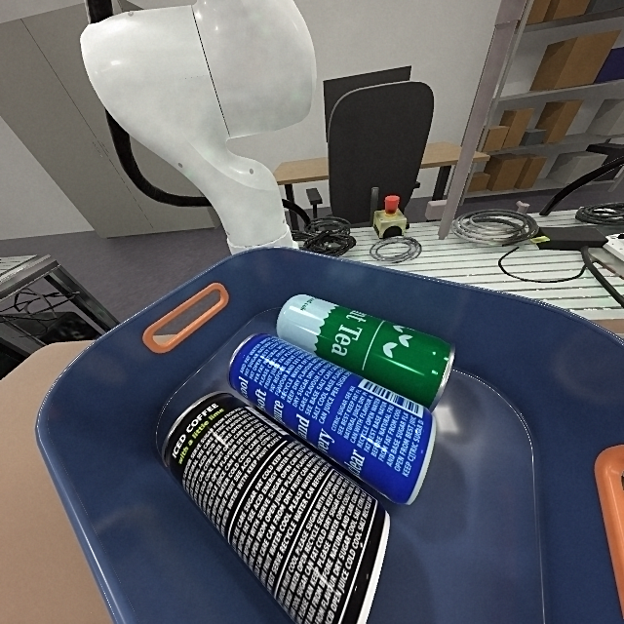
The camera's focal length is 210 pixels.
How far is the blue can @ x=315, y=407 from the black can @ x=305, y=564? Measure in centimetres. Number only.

5.9

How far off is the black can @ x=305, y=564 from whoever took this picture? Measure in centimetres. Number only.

8.0

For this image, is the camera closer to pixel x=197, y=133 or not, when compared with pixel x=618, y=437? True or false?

false

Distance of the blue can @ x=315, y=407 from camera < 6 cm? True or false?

false

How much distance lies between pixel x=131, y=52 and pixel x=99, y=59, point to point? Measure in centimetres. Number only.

3.2

